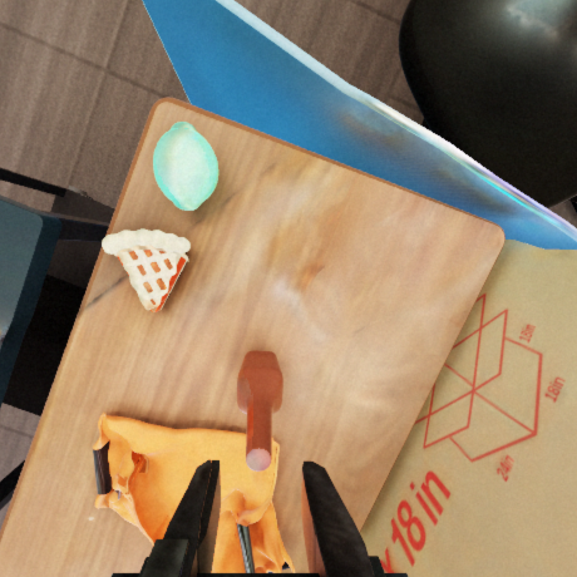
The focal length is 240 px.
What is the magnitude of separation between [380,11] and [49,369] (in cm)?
151.4

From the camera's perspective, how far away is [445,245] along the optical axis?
0.776ft

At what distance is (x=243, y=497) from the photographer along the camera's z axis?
245 mm

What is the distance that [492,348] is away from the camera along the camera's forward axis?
0.752ft

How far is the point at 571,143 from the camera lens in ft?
1.603

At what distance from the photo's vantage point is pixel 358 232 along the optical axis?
0.224 meters

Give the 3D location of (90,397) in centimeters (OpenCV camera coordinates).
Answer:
(-19.1, 10.0, 21.4)

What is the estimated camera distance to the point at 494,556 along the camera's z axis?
18.7 centimetres

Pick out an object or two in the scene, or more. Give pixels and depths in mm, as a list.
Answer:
- turquoise toy lemon [192,159]: 153 mm
- toy pie slice [157,255]: 184 mm
- reddish-brown toy bottle [267,388]: 177 mm

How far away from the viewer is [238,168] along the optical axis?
0.200m

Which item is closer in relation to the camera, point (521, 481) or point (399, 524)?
point (521, 481)

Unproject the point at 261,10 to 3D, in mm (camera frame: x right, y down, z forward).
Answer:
(-114, -1022, 814)

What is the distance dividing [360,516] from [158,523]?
0.196 metres

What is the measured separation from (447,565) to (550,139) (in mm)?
653

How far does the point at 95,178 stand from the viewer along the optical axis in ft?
2.702

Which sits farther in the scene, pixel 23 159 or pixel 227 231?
pixel 23 159

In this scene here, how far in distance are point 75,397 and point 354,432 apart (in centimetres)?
26.9
